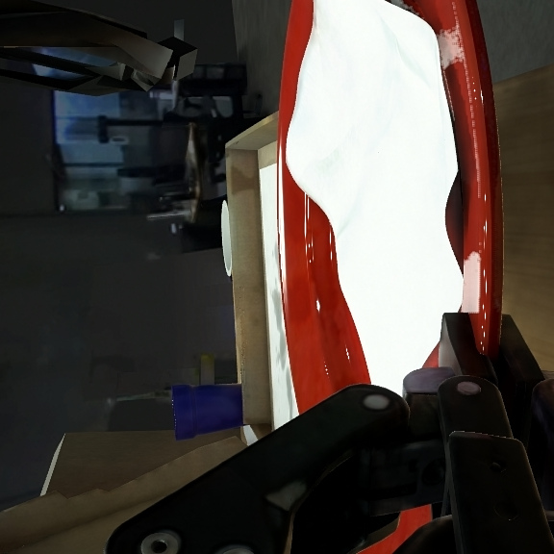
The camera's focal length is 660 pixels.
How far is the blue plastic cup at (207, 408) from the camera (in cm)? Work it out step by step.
Actual size ≈ 7.6 cm
Opposite edges: (204, 384), (211, 432)
Size in the image = sqrt((211 - 204)^2 + (432 - 384)^2) = 49 px
Depth = focal length * actual size / size in the image = 660 * 7.6 / 49 = 102.4 cm
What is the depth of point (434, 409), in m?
0.13
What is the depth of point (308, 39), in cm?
31.4
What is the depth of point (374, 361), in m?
0.28
